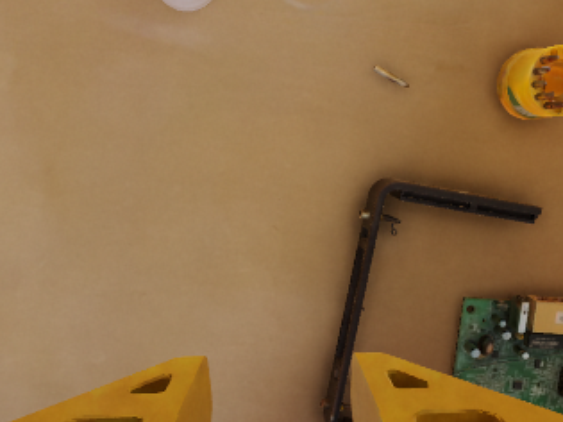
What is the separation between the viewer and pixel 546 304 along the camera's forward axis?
0.354 metres

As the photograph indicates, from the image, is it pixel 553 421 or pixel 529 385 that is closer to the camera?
pixel 553 421

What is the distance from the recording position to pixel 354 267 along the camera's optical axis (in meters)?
0.353

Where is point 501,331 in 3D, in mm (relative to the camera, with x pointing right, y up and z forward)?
(143, -79, 359)

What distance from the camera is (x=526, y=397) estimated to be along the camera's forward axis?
37.9 cm

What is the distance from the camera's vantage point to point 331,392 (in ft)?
1.173

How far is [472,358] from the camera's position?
1.217 feet

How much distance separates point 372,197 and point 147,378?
10.47 inches

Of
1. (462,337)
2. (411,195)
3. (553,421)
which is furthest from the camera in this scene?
(462,337)

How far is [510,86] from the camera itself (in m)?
0.335

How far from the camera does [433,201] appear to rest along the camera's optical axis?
0.334 m

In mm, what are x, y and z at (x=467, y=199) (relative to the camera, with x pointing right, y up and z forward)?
(113, 7, 332)

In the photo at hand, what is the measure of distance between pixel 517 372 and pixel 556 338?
0.035 metres

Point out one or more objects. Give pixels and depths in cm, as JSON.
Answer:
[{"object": "orange bit holder", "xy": [519, 77], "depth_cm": 32.4}]

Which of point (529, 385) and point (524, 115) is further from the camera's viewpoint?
point (529, 385)

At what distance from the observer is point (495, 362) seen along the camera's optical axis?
0.373 metres

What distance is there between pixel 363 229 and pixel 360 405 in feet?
0.864
